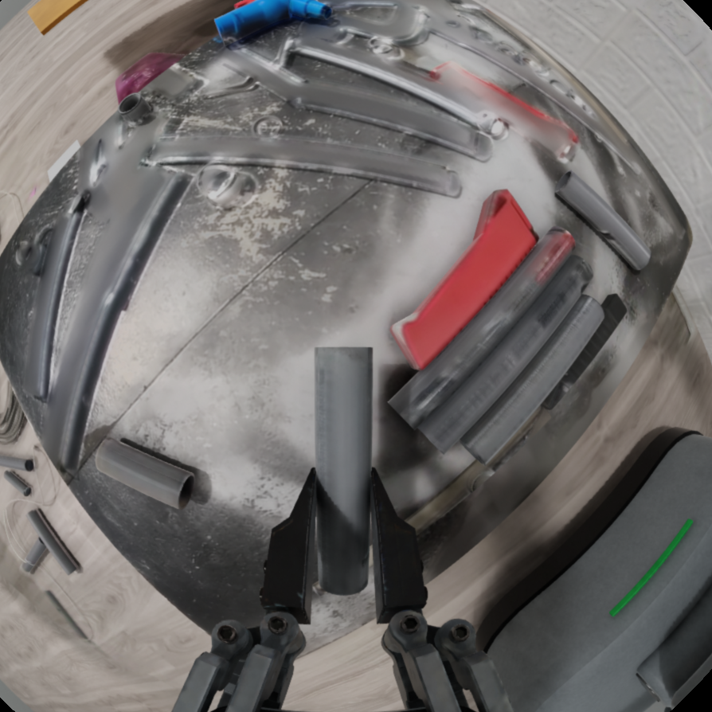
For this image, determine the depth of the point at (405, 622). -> 2.6in.
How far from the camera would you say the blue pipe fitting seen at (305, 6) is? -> 6.5in.
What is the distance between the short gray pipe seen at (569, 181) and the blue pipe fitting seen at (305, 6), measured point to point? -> 9.8in.
